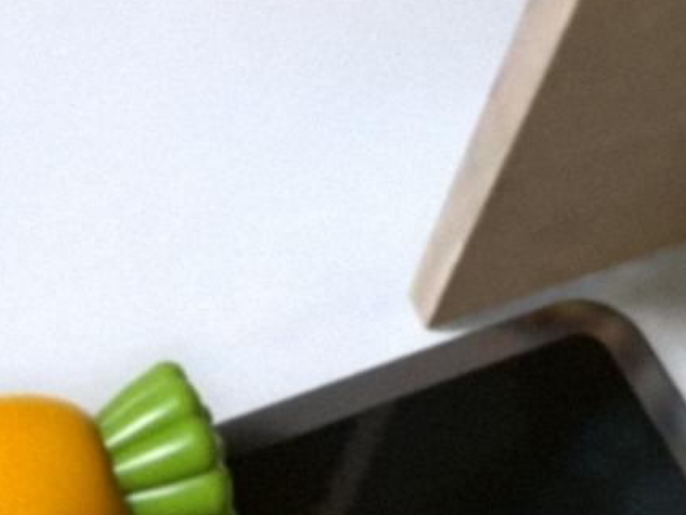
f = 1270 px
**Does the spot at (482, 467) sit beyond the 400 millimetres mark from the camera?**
no

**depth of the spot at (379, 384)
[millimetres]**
The depth of the spot at (379, 384) is 234 millimetres.

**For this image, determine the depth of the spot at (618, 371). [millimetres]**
The spot at (618, 371) lies at roughly 243 millimetres from the camera.

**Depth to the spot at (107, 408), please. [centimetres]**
Looking through the camera, the spot at (107, 408) is about 19.4 centimetres away.

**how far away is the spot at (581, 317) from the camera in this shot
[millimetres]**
The z-distance from the camera to the spot at (581, 317) is 248 millimetres.

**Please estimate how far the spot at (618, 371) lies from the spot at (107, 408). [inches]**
As the crow flies, the spot at (618, 371) to the spot at (107, 408) is 3.9 inches.

